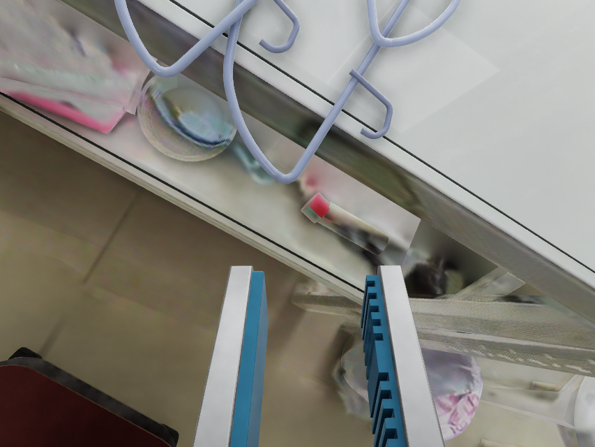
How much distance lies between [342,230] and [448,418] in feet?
1.931

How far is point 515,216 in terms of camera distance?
280 millimetres

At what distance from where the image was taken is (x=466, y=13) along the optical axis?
0.289 m

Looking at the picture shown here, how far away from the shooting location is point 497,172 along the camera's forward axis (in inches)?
11.04

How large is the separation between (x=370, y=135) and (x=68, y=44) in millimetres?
432

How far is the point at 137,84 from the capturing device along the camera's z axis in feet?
1.815

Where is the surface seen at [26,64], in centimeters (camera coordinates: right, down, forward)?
(-32.2, -18.8, 55.3)

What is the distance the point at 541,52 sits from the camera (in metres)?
0.304

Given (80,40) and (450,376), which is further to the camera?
(450,376)

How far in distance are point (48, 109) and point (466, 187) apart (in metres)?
0.544

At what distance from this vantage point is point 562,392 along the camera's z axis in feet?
3.015

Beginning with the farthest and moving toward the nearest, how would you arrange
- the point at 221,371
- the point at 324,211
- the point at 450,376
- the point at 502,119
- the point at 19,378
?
the point at 450,376, the point at 19,378, the point at 324,211, the point at 502,119, the point at 221,371

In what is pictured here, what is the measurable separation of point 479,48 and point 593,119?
0.323 feet

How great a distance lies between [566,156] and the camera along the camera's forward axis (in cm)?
29.9

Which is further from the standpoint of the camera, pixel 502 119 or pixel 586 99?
pixel 586 99

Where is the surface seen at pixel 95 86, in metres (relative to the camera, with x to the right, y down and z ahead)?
(-0.246, -0.167, 0.565)

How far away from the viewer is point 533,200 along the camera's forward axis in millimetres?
286
